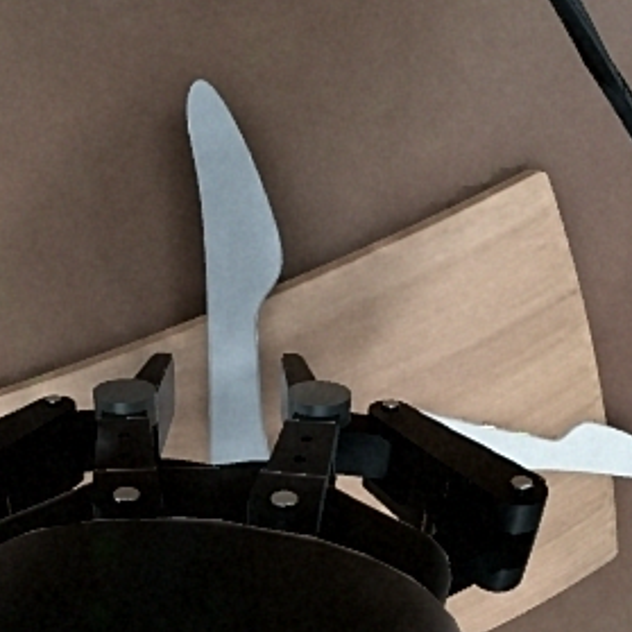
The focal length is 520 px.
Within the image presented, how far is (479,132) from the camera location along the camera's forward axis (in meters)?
0.198

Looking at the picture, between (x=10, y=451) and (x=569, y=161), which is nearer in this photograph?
(x=10, y=451)

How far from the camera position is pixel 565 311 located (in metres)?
0.208

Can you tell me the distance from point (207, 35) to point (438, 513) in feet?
0.583

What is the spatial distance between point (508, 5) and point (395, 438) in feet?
0.601

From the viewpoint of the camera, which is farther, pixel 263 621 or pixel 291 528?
pixel 291 528

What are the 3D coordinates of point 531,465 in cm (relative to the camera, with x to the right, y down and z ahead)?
(9.9, 7.3, 22.1)

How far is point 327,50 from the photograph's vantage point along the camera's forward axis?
18.1 cm

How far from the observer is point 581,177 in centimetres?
21.0

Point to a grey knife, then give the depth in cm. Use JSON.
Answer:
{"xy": [234, 277], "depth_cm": 18.1}

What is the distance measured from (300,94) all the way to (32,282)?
0.133m

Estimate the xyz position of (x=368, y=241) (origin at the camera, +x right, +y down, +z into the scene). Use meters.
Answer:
(0.021, -0.029, 0.203)

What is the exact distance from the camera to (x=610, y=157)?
0.688ft

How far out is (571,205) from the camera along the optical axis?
0.212 meters

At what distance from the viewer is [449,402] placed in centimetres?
21.0

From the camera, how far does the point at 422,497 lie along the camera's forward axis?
11.8cm

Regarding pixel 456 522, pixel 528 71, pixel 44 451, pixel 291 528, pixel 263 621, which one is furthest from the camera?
pixel 528 71

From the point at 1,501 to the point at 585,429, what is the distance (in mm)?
231
